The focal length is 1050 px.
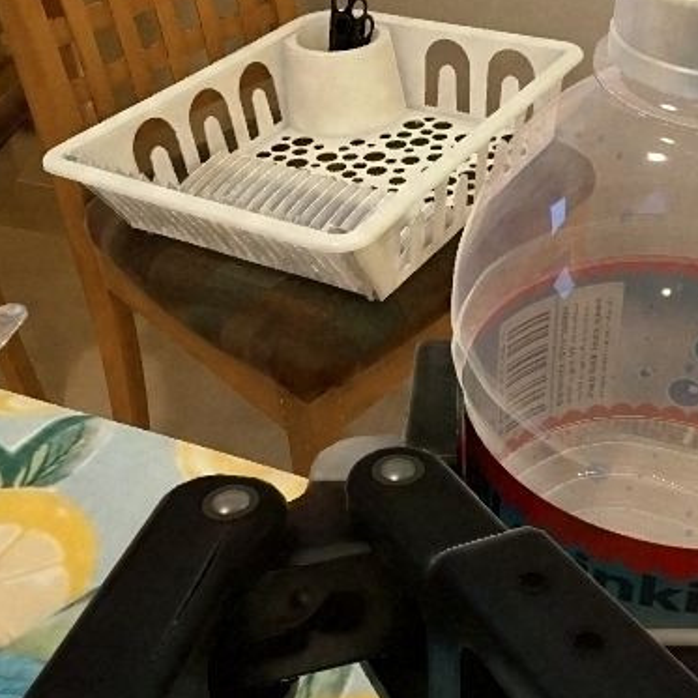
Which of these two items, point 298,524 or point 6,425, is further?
point 6,425

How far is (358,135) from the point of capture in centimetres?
116.6

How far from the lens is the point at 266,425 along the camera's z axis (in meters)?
1.508

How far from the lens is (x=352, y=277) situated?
0.896 m

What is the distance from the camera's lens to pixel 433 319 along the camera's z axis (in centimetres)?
97.0

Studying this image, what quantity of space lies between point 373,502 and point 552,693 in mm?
37

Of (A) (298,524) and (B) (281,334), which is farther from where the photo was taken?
(B) (281,334)

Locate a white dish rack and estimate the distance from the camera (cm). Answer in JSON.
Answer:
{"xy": [264, 223], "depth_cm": 82.6}

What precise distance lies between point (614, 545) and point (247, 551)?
0.047 metres

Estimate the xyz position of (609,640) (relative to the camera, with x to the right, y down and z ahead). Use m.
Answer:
(0.022, 0.024, 0.087)

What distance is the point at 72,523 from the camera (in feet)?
1.172

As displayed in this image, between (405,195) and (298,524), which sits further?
(405,195)

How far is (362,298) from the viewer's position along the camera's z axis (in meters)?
0.926

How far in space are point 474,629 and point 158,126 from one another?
1.152 meters

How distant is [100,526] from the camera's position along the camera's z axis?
1.164ft

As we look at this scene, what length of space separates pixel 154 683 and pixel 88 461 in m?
0.295

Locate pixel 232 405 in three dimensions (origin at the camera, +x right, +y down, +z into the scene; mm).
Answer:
(-164, 78, 1548)

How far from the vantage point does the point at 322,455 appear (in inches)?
5.40
